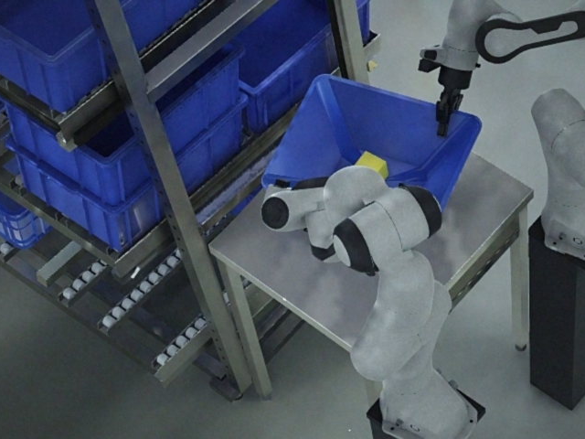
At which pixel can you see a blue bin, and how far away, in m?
(137, 212), 3.968 m

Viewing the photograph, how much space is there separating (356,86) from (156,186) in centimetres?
54.9

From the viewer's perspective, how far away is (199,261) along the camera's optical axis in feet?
13.536

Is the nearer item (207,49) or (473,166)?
(207,49)

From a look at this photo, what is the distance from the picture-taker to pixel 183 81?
13.514 feet

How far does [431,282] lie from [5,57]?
3.324 feet

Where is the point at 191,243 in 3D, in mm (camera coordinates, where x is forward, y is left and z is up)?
(4054, 240, -58)

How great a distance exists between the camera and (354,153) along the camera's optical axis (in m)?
4.100

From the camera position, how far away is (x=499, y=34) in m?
3.773

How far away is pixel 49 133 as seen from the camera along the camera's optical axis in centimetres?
380.3

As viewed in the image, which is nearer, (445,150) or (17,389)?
(445,150)

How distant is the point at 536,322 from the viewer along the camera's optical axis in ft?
14.381

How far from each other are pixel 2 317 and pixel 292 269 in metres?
1.305

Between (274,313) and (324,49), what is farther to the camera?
(274,313)

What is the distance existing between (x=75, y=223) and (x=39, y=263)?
3.384 feet

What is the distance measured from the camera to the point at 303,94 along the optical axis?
4307 millimetres

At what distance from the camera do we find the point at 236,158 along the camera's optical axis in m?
4.161

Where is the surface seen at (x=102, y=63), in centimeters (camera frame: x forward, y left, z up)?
(356.2, 39.6, 32.5)
